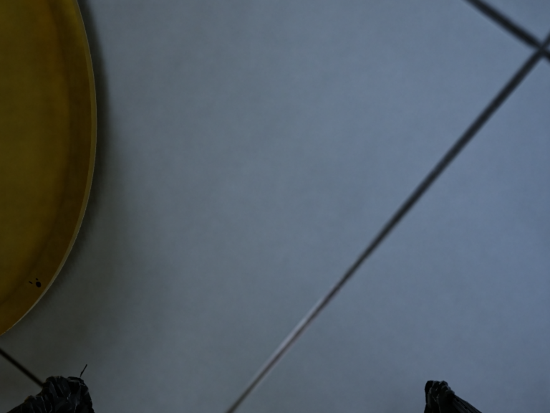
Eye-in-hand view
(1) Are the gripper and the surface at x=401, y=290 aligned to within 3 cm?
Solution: no
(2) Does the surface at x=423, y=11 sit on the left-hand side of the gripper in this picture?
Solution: no
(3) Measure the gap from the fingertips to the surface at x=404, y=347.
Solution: 14.2 cm
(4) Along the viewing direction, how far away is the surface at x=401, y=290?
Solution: 21.0 cm
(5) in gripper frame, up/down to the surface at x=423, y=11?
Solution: up: 8.4 cm
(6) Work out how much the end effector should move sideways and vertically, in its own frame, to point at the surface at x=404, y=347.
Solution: right: 6.8 cm, down: 6.9 cm
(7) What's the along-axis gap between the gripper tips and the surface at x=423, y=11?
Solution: 13.1 cm
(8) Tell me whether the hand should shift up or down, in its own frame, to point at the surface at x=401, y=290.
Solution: down
